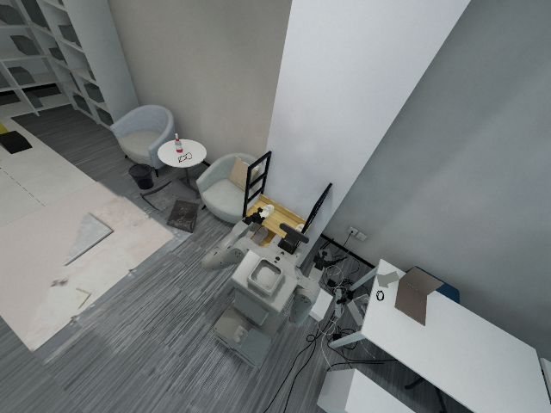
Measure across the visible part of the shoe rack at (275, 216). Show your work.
Physical size ≈ 60.2 cm
Edge pixels: (245, 188), (311, 223)
Size in pixels = √((311 - 245)² + (223 - 188)²) = 75 px
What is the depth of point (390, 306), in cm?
176.7
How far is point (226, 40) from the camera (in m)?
2.096
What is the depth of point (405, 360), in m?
1.522
